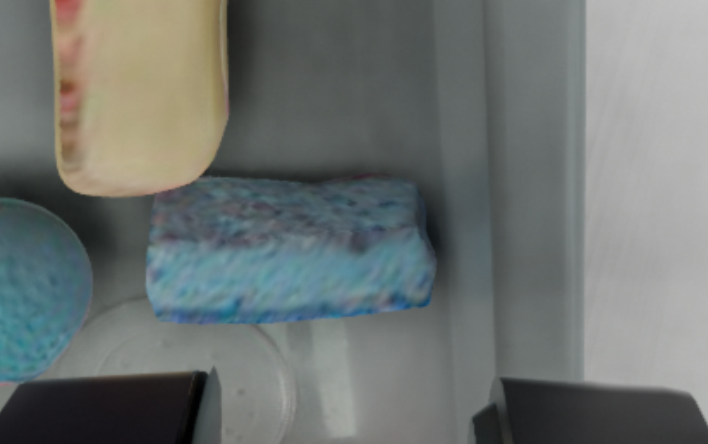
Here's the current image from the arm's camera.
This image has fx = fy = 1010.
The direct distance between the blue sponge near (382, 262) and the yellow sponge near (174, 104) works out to 0.06m.
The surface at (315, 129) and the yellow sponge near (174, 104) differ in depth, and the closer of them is the yellow sponge near (174, 104).
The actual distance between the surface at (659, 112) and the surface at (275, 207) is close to 0.09m.
